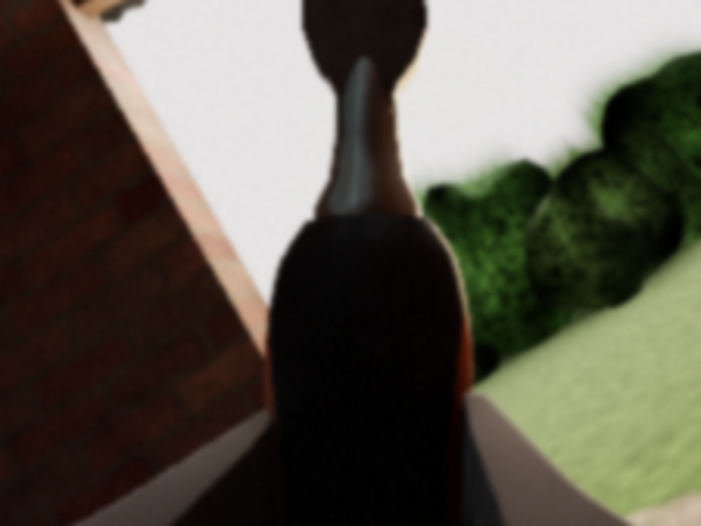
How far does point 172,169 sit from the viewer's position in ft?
5.740

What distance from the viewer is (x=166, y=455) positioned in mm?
1621

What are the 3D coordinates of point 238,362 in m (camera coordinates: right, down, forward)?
(-0.232, 0.205, 1.596)

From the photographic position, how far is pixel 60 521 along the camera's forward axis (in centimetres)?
166.1

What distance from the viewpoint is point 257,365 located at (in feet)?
5.211

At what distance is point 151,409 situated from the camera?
5.347 feet

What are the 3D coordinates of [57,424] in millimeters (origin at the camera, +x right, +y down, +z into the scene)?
(-625, 337, 1668)

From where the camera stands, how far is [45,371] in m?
1.676

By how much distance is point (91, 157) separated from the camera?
166.8 centimetres

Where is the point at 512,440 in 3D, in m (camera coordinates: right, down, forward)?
(0.016, 0.017, 0.069)

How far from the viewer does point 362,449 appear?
0.275ft

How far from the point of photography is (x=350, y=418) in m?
0.084

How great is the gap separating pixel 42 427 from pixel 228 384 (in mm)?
425
